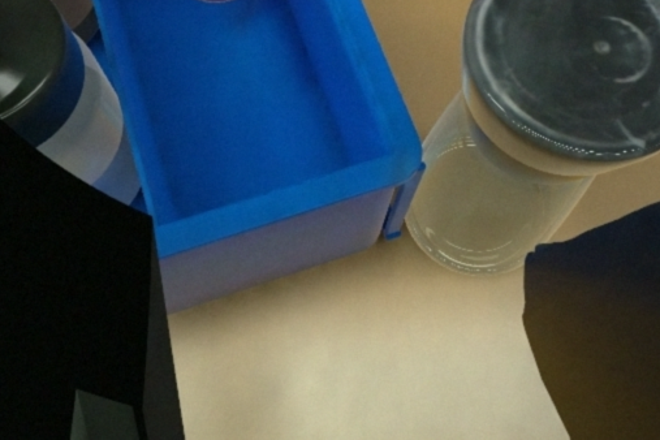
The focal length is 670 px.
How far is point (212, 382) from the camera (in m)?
0.27
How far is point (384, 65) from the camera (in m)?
0.22
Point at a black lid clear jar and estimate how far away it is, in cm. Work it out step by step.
Pixel: (563, 21)
Edge pixels: (466, 15), (596, 175)
Apparent size = √((596 - 466)² + (175 - 15)²) = 206 px
Physical size ≈ 5.2 cm
Depth = focal length · physical size / apparent size = 670 · 5.2 / 206 = 16.9 cm
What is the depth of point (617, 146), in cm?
16.2
